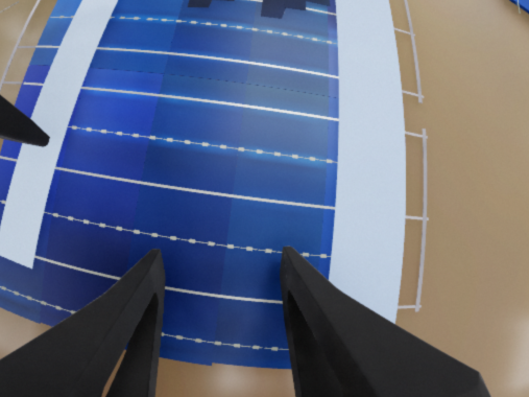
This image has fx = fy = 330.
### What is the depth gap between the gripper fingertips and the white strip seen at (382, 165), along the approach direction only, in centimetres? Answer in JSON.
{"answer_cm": 2.6}

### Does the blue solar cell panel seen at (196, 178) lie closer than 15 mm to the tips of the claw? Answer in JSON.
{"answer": false}

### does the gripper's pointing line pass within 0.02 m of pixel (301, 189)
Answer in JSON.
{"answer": false}

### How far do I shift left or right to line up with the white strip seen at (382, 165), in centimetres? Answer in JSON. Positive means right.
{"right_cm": 6.4}

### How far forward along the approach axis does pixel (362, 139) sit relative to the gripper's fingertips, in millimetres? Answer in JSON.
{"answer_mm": 33}

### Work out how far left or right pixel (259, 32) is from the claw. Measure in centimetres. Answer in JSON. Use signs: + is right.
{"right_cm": 1.7}

